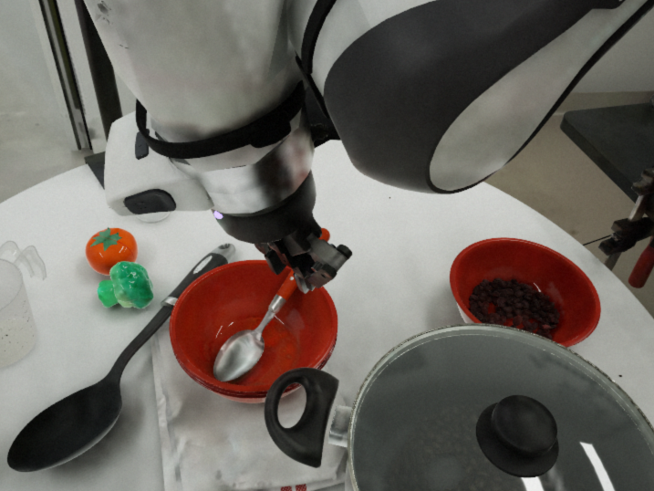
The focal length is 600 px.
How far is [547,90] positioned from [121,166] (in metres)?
0.25

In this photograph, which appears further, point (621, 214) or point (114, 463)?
point (621, 214)

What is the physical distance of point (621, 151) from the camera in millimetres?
806

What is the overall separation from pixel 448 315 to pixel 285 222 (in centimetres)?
35.6

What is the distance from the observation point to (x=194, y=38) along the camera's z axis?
24.8 centimetres

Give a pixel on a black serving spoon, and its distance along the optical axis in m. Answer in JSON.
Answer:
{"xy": [58, 421], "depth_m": 0.561}

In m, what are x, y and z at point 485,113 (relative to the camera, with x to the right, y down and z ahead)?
(0.061, -0.050, 0.228)

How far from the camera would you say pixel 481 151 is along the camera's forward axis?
24.2 cm

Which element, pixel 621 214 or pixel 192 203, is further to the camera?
pixel 621 214

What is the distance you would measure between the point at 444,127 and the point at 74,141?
2074 mm

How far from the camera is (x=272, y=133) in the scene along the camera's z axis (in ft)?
1.01

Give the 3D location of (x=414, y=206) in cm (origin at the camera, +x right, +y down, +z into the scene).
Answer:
(12.2, -5.4, 83.4)

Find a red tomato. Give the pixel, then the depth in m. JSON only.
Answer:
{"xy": [125, 247], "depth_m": 0.689}

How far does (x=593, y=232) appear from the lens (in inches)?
76.68

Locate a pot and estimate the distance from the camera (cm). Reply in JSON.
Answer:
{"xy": [306, 440], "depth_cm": 45.6}

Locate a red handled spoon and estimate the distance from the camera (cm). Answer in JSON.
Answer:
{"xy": [252, 348], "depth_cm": 61.0}

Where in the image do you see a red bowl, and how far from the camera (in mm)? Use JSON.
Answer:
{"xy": [578, 287], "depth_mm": 679}

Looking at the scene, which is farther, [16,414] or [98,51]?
[98,51]

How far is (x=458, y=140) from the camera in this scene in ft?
0.76

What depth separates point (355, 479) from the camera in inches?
16.97

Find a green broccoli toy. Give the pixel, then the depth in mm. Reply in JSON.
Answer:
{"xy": [128, 291], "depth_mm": 640}

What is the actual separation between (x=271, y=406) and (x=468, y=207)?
479 mm

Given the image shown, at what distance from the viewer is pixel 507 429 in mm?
418
